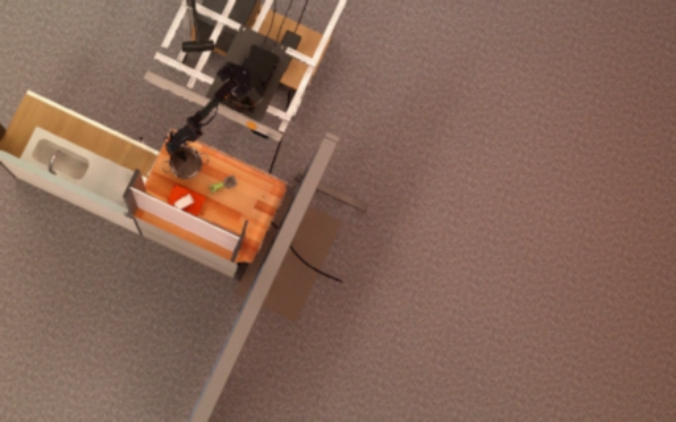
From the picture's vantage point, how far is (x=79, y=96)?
14.168 feet

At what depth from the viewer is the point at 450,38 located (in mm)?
4502

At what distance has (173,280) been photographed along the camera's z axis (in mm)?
4277

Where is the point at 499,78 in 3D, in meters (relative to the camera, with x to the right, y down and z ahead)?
(0.599, -0.491, 4.505)

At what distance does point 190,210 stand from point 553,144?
4.913ft

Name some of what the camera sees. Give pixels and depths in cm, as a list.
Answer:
- orange cloth (192, 207): 370.5 cm

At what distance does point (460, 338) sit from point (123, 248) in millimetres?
1239

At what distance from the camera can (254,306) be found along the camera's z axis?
135.48 inches

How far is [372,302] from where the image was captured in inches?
171.19

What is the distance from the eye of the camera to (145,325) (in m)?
4.247

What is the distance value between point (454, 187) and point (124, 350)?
4.311 ft

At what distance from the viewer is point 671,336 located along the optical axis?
445.9cm

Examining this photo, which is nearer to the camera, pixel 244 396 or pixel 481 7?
pixel 244 396

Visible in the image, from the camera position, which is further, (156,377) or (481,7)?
(481,7)

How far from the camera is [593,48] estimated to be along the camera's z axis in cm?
456.1

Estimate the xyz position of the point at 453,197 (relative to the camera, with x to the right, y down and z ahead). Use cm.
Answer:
(42.1, -5.0, 442.9)

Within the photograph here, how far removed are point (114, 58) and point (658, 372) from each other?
2273 mm
